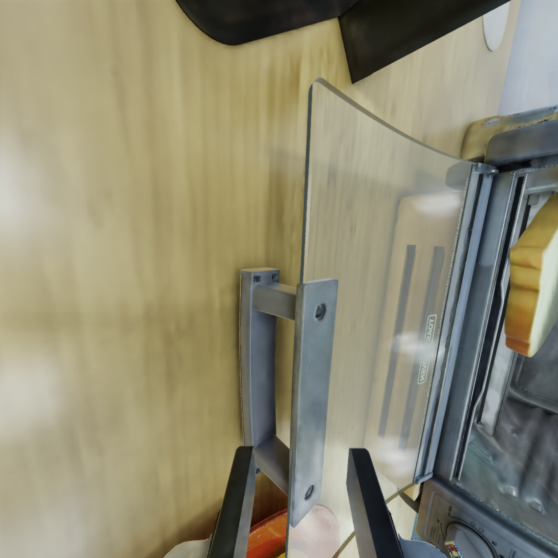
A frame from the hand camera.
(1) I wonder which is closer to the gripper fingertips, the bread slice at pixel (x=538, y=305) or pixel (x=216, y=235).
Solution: Pixel (x=216, y=235).
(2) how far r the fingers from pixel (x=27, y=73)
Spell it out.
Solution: One hundred sixty-seven millimetres.
